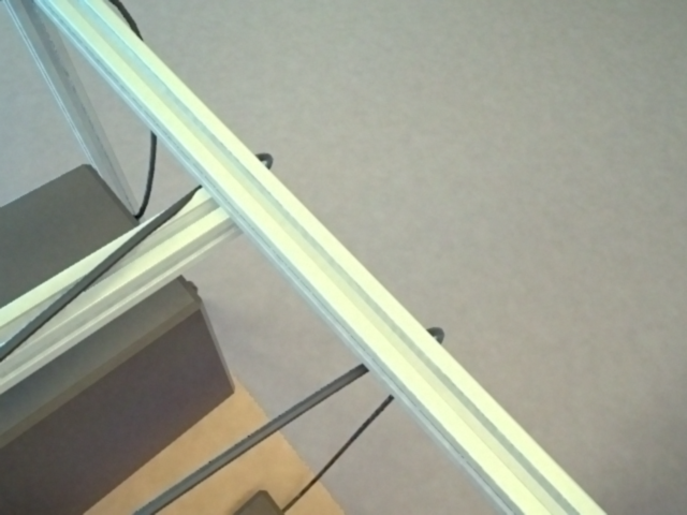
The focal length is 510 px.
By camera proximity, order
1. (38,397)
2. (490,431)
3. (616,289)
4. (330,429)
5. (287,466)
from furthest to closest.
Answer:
(616,289) > (330,429) > (287,466) > (38,397) > (490,431)

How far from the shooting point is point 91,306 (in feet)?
0.64

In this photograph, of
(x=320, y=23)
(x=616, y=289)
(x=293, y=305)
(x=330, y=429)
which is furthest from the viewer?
(x=320, y=23)

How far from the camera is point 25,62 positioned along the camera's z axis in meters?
1.02

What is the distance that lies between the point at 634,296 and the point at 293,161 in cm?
65.1

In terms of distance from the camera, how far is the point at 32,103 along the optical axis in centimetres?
97.0

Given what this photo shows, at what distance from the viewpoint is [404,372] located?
0.17 metres

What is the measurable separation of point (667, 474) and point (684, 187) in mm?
566

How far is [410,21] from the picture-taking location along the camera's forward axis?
1.18 metres

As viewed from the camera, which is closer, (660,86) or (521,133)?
(521,133)

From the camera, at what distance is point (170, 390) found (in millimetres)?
433

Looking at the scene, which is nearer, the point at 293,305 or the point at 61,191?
the point at 61,191

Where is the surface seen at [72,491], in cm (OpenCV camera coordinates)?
(-23.4, 20.3, 44.5)

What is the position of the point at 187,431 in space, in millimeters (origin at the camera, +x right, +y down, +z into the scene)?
(-170, 190, 561)

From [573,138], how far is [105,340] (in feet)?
3.27

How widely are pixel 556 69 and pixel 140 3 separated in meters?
0.93

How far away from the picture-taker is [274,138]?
0.98 metres

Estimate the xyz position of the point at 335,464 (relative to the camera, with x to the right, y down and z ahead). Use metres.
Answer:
(-0.011, 0.289, 0.720)

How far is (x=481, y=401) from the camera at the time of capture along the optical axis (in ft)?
0.56

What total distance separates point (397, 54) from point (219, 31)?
0.39 meters

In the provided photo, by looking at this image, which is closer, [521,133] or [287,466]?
[287,466]

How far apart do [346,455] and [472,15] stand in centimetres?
102.2

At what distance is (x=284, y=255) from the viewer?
0.625 feet
